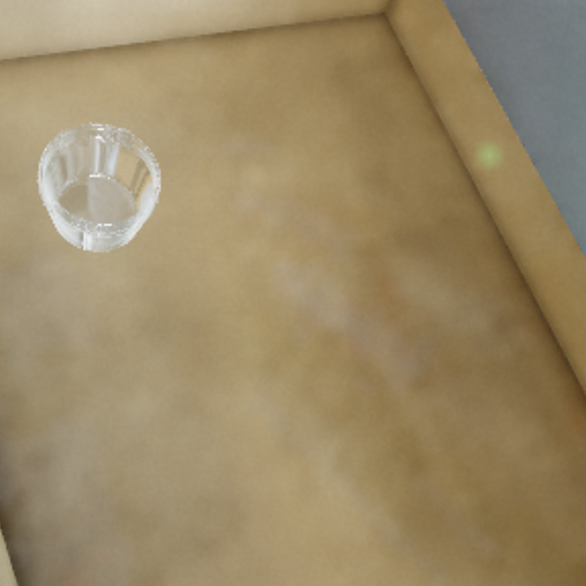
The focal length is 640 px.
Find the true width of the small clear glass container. approx. 0.082 metres
